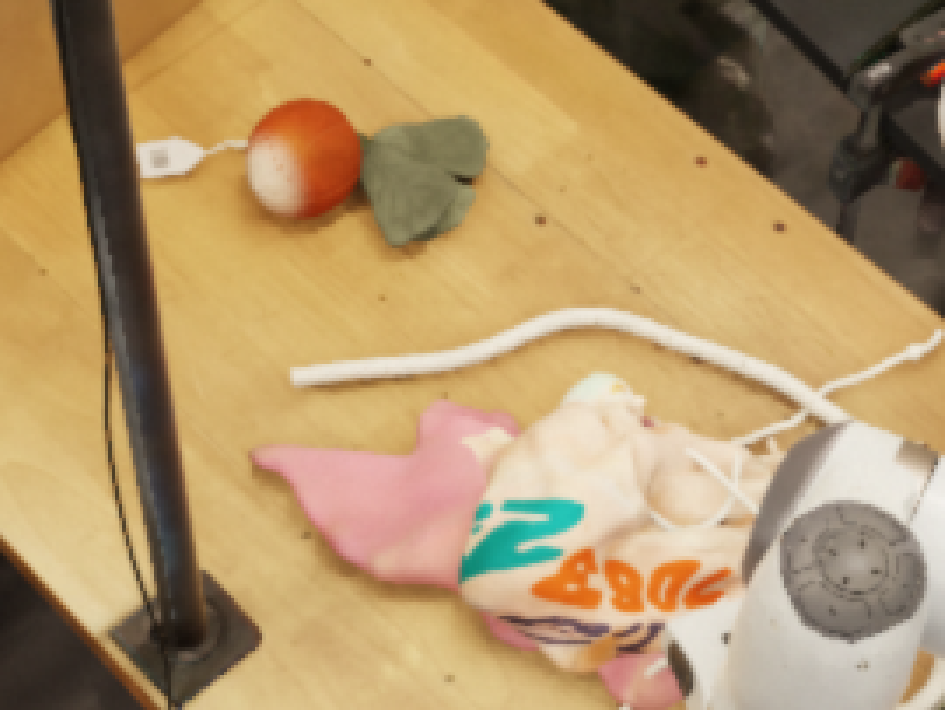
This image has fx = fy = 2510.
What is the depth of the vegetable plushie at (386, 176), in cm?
187.1
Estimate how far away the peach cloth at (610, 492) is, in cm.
161.7
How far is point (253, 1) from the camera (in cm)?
196.2
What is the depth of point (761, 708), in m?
1.22
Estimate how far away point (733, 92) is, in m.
2.92
